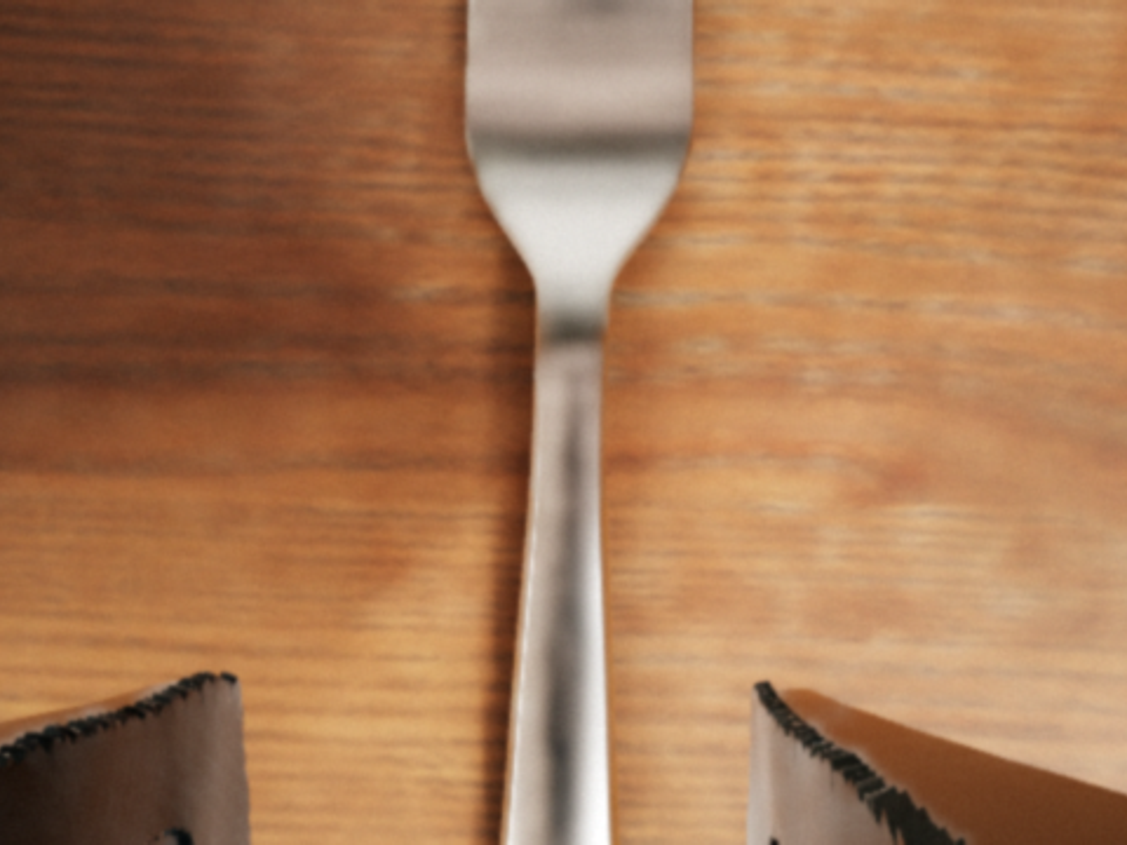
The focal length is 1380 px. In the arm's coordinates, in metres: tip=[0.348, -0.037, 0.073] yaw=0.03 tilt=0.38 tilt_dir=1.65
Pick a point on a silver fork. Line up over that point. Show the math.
Silver fork: pixel (590, 76)
Going straight down, the gripper lands at: (529, 712)
Error right in the image ≈ 0.006 m
Error up in the image ≈ 0.070 m
Image right, in the arm's axes = (cos(yaw), sin(yaw)) = (cos(0.03), sin(0.03)) = (1.000, 0.030)
Image up, in the arm's axes = (-sin(yaw), cos(yaw)) = (-0.030, 1.000)
Move = error right * image right + error up * image up = 0.006 * (1.000, 0.030) + 0.070 * (-0.030, 1.000) = (0.004, 0.070) m
Goal = tip + move = (0.348, -0.037) + (0.004, 0.070) = (0.352, 0.033) m
Length of the move = sqrt(0.004^2 + 0.070^2) = 0.070 m
Lined up before moving (within 0.02 m)? 0.070 >= 0.02, so no
